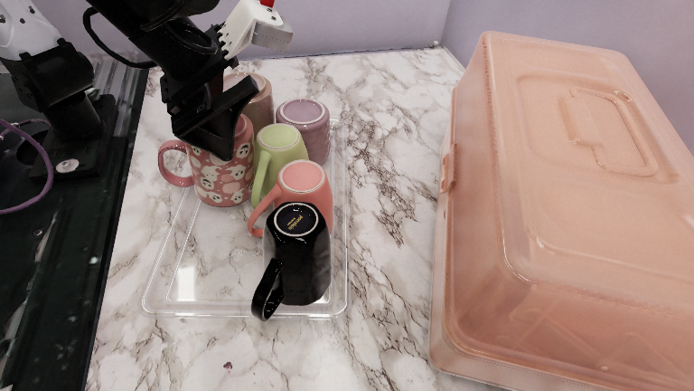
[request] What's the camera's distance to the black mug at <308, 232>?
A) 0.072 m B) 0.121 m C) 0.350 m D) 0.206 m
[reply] C
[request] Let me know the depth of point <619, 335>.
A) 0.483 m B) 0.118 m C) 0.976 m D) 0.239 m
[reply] D
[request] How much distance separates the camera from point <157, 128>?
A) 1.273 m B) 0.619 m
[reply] B
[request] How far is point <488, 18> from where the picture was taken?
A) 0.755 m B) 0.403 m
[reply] A
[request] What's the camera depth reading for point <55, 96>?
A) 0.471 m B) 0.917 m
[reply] A
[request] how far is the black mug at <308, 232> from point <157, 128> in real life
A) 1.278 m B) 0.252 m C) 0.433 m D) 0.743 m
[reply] C
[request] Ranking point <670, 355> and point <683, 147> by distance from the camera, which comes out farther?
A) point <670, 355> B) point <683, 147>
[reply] B
